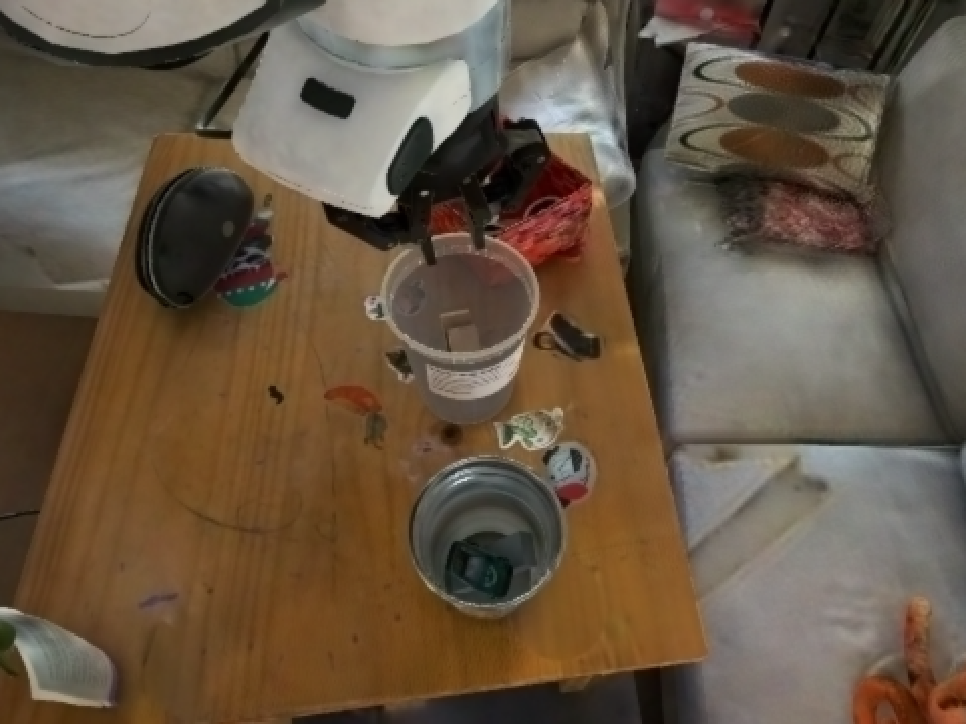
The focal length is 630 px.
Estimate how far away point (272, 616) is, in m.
0.466
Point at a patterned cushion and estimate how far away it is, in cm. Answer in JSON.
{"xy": [753, 131], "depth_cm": 143.0}
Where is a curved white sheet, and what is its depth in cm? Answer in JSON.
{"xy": [51, 676], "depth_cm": 36.2}
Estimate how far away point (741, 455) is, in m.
1.220
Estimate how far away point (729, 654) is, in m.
1.033
